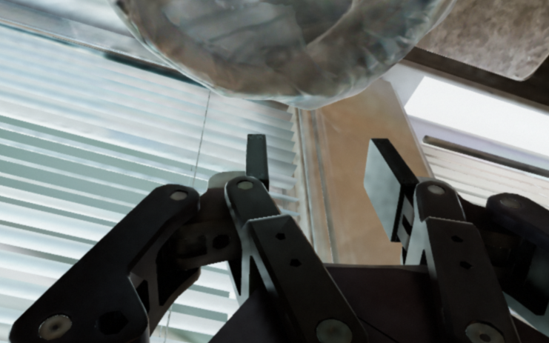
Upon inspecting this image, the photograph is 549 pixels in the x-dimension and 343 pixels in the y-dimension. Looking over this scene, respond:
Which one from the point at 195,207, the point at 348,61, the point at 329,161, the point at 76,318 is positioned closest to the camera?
the point at 76,318

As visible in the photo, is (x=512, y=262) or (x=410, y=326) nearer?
(x=410, y=326)

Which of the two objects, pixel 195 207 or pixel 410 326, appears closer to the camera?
pixel 410 326

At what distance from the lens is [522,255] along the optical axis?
0.437 ft

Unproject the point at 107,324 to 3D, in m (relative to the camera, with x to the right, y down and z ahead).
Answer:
(-0.031, 0.028, 0.083)

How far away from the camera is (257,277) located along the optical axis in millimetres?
106

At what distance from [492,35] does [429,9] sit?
1.182 ft

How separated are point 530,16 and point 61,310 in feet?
2.095

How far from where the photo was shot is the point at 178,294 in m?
0.122

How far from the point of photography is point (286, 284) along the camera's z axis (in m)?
0.086

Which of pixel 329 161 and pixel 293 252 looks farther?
pixel 329 161

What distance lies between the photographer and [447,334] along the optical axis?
3.12 inches

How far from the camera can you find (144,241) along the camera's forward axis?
10.1cm

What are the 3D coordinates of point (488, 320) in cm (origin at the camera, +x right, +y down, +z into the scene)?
(3.7, 2.5, 8.1)

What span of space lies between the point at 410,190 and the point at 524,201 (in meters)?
0.030

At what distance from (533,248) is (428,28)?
0.193 m

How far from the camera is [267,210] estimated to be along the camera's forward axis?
114mm

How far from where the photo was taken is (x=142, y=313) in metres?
0.082

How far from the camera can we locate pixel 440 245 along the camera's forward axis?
0.100 meters

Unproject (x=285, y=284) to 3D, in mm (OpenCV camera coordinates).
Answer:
(2, 21, 86)

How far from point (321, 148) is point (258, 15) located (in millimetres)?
207

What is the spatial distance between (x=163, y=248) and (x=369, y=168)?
0.084 metres

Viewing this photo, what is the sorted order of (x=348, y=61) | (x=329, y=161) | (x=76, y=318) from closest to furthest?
(x=76, y=318) < (x=348, y=61) < (x=329, y=161)
